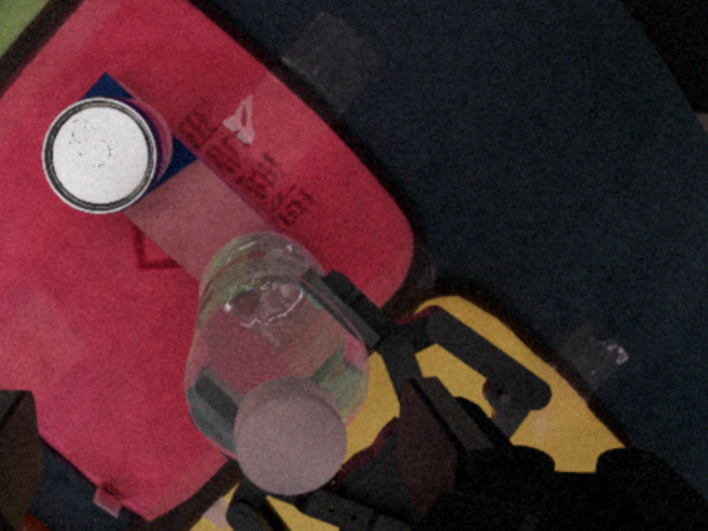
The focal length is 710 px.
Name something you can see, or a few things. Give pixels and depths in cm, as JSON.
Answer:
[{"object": "drink can", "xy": [103, 136], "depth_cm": 29.1}, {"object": "water bottle", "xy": [229, 348], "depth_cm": 23.2}]

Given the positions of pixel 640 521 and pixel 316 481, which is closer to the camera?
pixel 640 521

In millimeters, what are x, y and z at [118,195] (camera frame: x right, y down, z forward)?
(-102, -30, 298)

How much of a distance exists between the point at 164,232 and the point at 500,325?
250 millimetres

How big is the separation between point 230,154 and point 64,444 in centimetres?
23.9

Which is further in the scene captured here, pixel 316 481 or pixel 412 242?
pixel 412 242

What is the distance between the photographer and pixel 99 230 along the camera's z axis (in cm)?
43.9

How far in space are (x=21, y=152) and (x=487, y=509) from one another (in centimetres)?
41.9

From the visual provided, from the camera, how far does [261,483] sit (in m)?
0.199

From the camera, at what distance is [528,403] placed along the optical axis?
27.0 cm

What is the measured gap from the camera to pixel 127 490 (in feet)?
1.593

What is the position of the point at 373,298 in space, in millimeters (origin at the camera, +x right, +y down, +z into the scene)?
(14, 23, 488)

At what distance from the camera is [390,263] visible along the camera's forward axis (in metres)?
0.484

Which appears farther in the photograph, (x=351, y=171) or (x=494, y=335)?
(x=494, y=335)

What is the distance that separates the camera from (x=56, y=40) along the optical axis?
1.346ft

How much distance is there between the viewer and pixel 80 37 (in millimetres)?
413

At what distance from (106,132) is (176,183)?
0.351 ft

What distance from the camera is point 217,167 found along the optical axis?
0.443m
